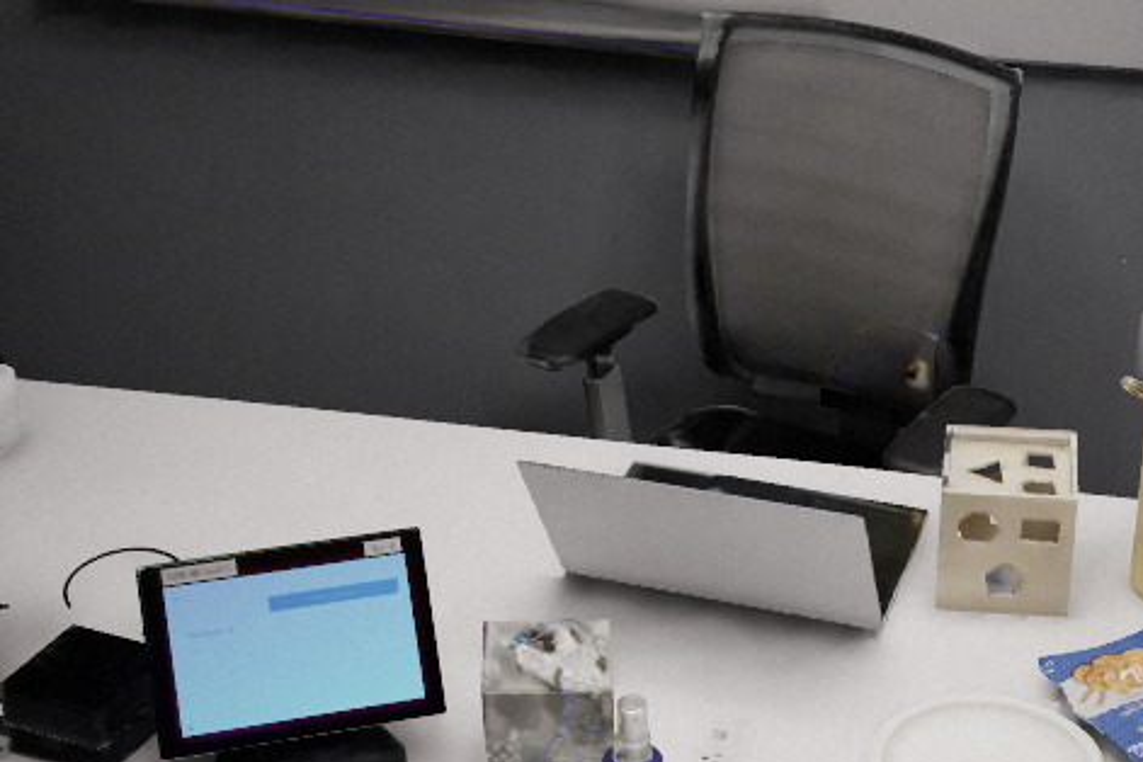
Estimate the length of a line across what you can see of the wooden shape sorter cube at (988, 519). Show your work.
Real size ~ 13.5 cm
Edge pixels: (939, 517), (1074, 524)
Apparent size = sqrt((1074 - 939)**2 + (524 - 517)**2) = 135 px
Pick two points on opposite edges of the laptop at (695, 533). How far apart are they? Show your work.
Real size ~ 40.3 cm
Edge pixels: (533, 506), (907, 570)
Apparent size = sqrt((907 - 533)**2 + (570 - 506)**2) = 379 px
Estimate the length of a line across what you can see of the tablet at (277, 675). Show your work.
Real size ~ 25.4 cm
Edge pixels: (151, 694), (438, 653)
Apparent size = sqrt((438 - 151)**2 + (694 - 653)**2) = 290 px
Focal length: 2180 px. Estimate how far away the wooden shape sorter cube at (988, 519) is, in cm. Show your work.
Distance from the camera = focal length * real size / apparent size = 2180 * 13.5 / 135 = 218.0 cm
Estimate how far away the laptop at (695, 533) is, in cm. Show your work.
Distance from the camera = focal length * real size / apparent size = 2180 * 40.3 / 379 = 231.8 cm
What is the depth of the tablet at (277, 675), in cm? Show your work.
Distance from the camera = focal length * real size / apparent size = 2180 * 25.4 / 290 = 190.9 cm
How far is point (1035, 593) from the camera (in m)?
2.220
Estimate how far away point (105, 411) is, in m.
2.584
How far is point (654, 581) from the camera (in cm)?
224.9
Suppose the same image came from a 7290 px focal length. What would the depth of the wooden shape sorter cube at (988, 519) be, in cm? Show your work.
Distance from the camera = focal length * real size / apparent size = 7290 * 13.5 / 135 = 729.0 cm
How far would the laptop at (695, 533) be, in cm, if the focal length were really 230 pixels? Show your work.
Distance from the camera = focal length * real size / apparent size = 230 * 40.3 / 379 = 24.5 cm
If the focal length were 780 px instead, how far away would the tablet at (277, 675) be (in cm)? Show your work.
Distance from the camera = focal length * real size / apparent size = 780 * 25.4 / 290 = 68.3 cm
